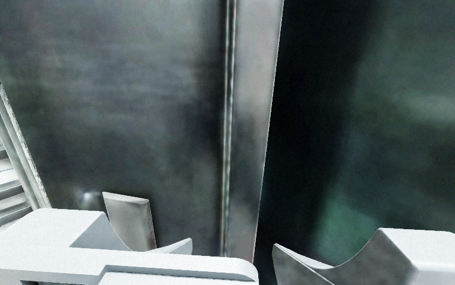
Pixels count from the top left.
Is the tool tip closer to pixel (0, 199) or pixel (276, 119)?
A) pixel (276, 119)
B) pixel (0, 199)
=> A
Left or right of the gripper: pixel (108, 126)?
A) left
B) right
=> A
how far forward must the claw go to be level with pixel (108, 126)
A) 1.1 cm
B) 2.7 cm
C) 1.7 cm
=> B
Which vertical way does the arm shift, in its camera's picture, to aim straight at pixel (108, 126)?
A) down
B) up
=> B
